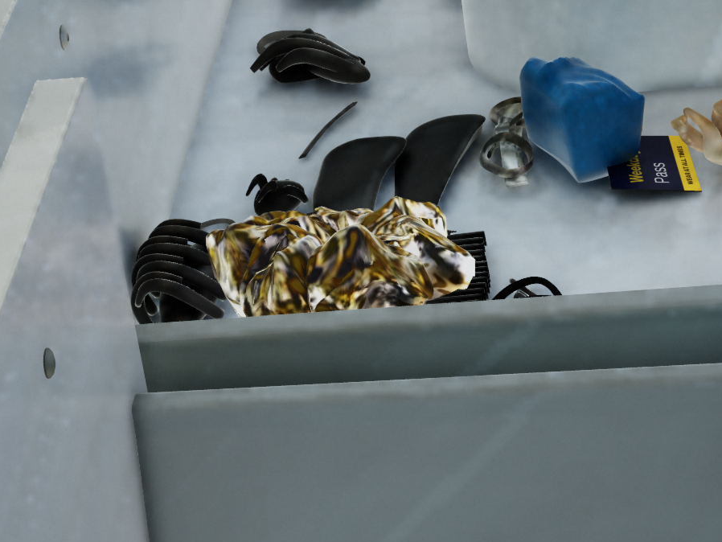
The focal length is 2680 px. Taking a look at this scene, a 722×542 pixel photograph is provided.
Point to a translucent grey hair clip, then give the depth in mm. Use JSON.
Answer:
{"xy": [506, 123], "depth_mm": 1207}

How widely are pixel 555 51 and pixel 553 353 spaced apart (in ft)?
0.966

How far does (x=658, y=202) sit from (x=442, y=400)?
252 mm

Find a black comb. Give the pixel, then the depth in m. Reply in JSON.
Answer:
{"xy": [366, 163], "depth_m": 1.196}

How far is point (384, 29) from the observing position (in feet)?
4.366

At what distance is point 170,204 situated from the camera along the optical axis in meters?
1.201

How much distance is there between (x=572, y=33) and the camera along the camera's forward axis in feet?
4.021

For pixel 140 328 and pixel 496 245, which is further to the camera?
pixel 496 245

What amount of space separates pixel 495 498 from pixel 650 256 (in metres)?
0.206

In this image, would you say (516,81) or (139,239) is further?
(516,81)

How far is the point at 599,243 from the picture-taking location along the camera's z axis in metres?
1.127

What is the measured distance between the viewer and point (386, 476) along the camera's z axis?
0.942m

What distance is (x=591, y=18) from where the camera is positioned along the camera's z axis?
1.221m

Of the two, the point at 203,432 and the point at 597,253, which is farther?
the point at 597,253

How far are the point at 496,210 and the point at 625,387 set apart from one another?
0.252 metres

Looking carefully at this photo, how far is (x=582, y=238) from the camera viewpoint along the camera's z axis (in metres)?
1.132

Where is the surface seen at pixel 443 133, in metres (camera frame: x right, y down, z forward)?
(0.037, -0.062, 1.214)

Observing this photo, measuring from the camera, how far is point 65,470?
0.847 meters

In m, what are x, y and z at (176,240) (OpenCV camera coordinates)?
(-0.077, -0.013, 1.123)
